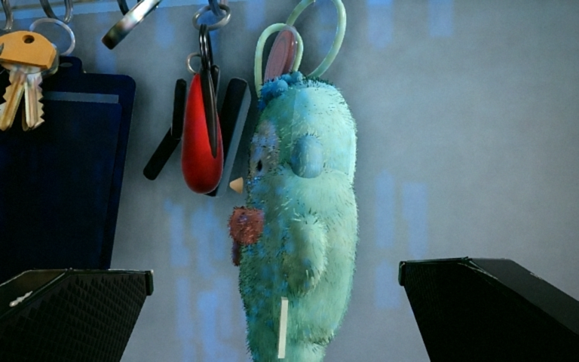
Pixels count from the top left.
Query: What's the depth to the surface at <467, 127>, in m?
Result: 0.157
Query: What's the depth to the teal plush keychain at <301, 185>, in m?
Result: 0.104
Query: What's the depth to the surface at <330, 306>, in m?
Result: 0.101
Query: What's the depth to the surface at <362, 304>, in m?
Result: 0.173
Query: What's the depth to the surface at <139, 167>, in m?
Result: 0.194
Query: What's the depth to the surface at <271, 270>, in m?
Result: 0.101
